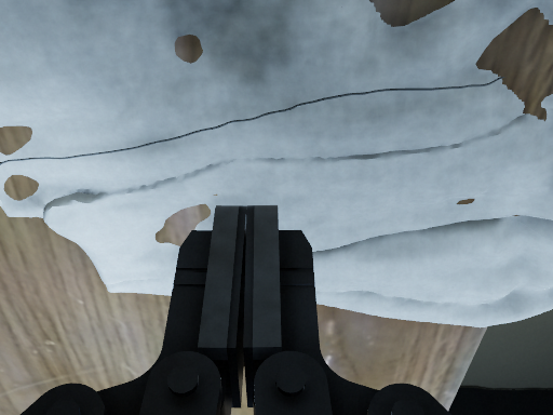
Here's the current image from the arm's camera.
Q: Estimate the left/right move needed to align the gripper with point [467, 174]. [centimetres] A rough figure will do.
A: right by 6 cm
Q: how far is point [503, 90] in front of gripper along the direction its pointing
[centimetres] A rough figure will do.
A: ~5 cm
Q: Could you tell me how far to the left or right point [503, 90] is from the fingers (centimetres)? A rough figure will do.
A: right by 7 cm
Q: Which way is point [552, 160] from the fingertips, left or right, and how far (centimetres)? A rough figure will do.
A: right by 8 cm
